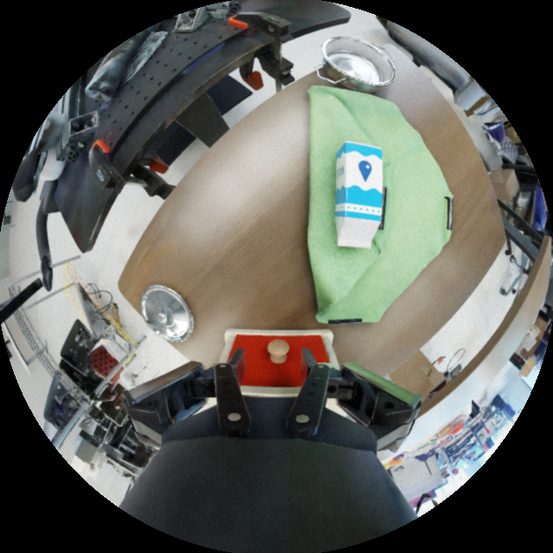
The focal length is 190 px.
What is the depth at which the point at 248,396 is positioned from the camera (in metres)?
0.083

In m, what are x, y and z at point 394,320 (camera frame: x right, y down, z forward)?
(0.176, 0.065, 0.246)

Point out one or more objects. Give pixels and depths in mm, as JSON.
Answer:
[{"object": "silver pot", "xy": [358, 75], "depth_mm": 138}]

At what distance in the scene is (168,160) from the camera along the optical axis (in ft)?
2.115

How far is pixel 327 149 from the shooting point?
17.5 cm

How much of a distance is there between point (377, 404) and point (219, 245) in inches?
8.34

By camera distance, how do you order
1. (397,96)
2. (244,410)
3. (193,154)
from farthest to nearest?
(193,154)
(397,96)
(244,410)

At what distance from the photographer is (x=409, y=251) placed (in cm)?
21.2

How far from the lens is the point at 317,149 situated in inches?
6.79

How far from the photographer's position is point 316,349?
21.4cm

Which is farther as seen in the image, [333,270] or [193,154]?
[193,154]

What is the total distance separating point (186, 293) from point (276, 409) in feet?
0.689

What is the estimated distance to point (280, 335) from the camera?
244 millimetres

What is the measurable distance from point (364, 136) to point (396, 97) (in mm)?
105

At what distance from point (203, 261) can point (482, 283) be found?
1.926 metres

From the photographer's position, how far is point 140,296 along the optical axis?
9.60 inches

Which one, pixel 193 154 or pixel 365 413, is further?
pixel 193 154

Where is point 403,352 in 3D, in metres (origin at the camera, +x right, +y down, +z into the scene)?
(0.220, 0.133, 0.267)
